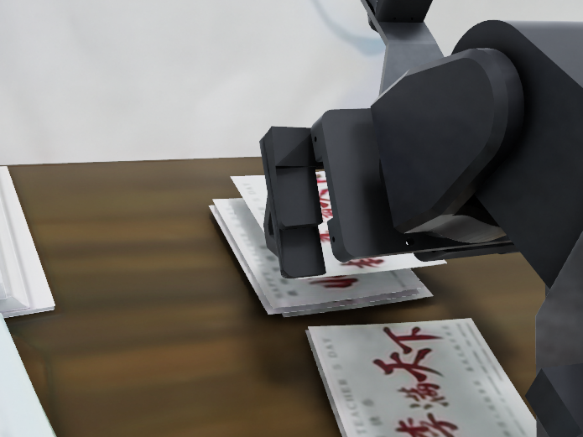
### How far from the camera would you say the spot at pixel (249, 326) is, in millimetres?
395 millimeters

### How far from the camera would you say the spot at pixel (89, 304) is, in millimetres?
393 millimeters

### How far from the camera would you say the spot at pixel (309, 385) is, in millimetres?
363 millimeters

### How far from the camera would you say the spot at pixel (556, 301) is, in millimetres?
208 millimeters

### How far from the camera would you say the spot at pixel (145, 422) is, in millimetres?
331 millimeters

